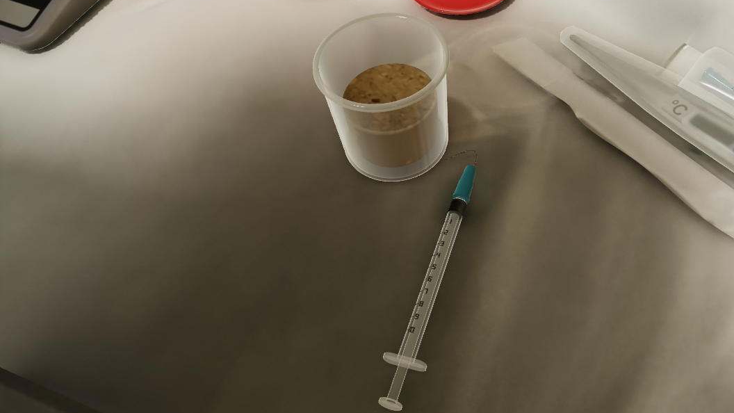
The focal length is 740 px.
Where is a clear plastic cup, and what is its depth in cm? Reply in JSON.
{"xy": [406, 133], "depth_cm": 30.8}
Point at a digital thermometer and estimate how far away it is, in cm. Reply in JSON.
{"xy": [718, 119], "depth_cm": 32.8}
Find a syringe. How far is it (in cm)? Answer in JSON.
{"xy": [411, 345], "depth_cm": 27.8}
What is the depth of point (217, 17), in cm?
41.6
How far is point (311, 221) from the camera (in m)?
0.326
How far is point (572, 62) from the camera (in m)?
0.374
